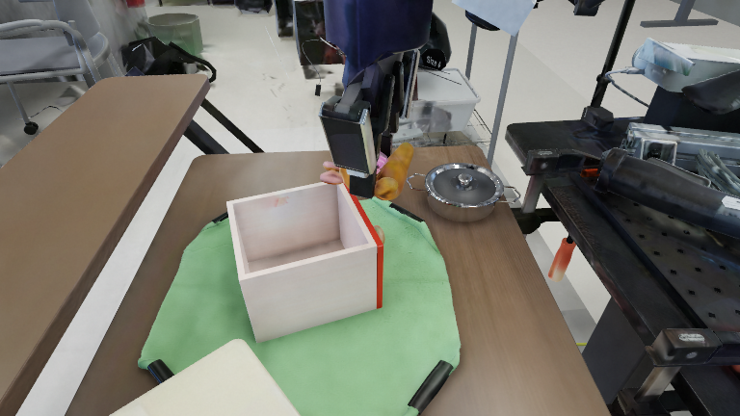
Judging by eye, the pot at pixel (434, 201) is 21.7 in from the camera.
From the lens, the orange plush toy at pixel (389, 182) is about 13.7 in away.
Of the spot at pixel (407, 205) and the spot at pixel (37, 412), the more remote from the camera is the spot at pixel (37, 412).
The 3D distance between the spot at pixel (651, 272) and the orange plush toy at pixel (389, 182) comes to 11.2 in.
Out of the spot at pixel (416, 219) and the spot at pixel (651, 272), the one further from the camera is the spot at pixel (416, 219).
The distance of the spot at pixel (391, 133) from the pot at pixel (434, 201) is about 7.3 in.
